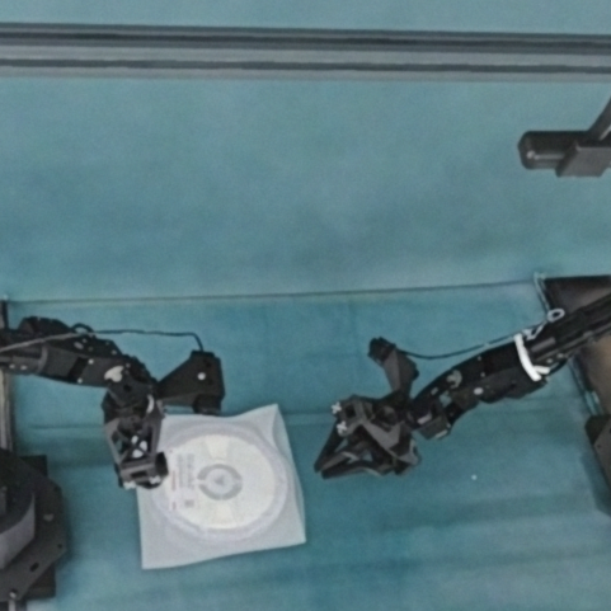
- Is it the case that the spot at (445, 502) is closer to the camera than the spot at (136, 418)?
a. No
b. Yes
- a. No
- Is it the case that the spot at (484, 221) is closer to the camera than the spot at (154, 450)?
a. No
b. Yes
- a. No
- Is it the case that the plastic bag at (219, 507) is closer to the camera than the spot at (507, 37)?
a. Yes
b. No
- b. No
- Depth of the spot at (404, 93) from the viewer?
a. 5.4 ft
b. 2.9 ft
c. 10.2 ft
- a. 5.4 ft
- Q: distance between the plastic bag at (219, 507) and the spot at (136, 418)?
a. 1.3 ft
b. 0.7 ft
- b. 0.7 ft
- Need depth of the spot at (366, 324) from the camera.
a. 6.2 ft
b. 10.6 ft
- a. 6.2 ft
